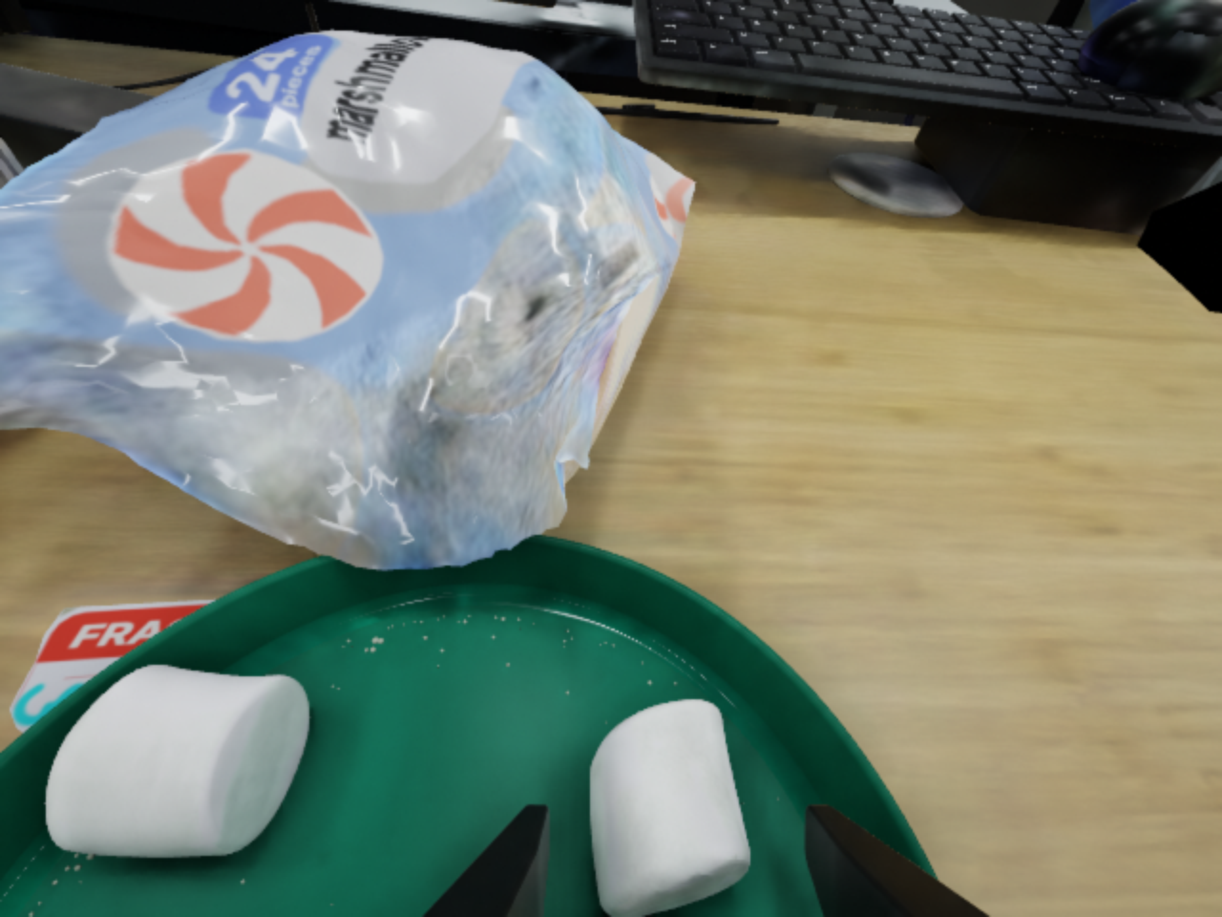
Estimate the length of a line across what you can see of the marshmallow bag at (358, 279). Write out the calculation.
True span ≈ 13.3 cm
Opposite edges: (50, 156), (622, 385)
Apparent span = sqrt((622 - 50)^2 + (385 - 156)^2) = 616 px
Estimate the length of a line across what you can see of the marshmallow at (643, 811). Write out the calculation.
True span ≈ 2.9 cm
Opposite edges: (590, 823), (736, 791)
Apparent span = sqrt((736 - 590)^2 + (823 - 791)^2) = 149 px
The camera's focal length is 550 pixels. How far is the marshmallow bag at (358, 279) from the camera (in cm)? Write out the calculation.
Distance = focal length * true span / apparent span = 550 * 13.3 / 616 = 11.9 cm
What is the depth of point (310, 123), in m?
0.13
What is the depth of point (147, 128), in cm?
12.4
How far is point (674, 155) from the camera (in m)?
0.34
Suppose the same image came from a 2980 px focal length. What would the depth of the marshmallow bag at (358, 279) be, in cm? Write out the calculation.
Distance = focal length * true span / apparent span = 2980 * 13.3 / 616 = 64.3 cm
